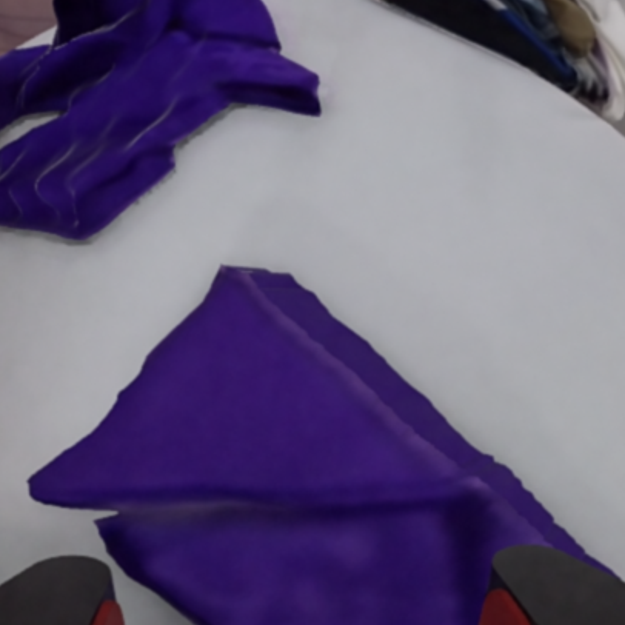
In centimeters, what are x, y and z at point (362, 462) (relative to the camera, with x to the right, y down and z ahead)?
(2.2, 6.3, 17.3)

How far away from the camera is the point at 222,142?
0.299m

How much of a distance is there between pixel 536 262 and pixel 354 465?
0.193 m

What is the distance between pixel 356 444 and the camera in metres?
0.177

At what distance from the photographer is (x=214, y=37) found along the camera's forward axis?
1.056ft

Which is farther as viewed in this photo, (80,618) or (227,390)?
(227,390)

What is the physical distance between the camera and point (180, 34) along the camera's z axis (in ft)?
1.069

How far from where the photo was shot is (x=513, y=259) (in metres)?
0.264

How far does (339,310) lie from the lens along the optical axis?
0.235 metres

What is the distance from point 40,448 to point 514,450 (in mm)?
255

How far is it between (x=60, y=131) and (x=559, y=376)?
16.31 inches

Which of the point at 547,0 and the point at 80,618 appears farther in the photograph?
the point at 547,0

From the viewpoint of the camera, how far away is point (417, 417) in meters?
0.189

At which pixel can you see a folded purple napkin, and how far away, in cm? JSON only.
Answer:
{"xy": [216, 470], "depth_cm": 17.3}

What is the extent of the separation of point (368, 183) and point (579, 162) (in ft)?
0.735

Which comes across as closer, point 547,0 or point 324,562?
point 324,562

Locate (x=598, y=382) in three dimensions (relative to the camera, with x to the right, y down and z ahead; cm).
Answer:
(18.2, 3.8, 22.6)

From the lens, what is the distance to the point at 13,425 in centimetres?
18.9
